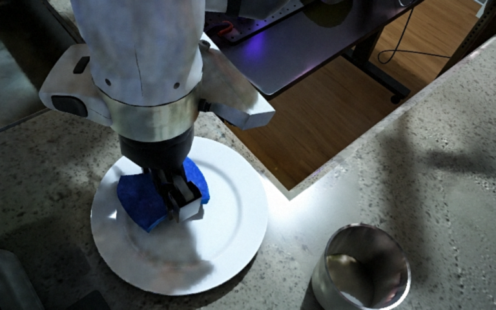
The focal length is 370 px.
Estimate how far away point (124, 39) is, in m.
0.224
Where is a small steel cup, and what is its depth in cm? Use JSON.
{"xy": [382, 271], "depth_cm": 43.9}
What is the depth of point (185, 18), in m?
0.228
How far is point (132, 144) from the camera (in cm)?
33.0
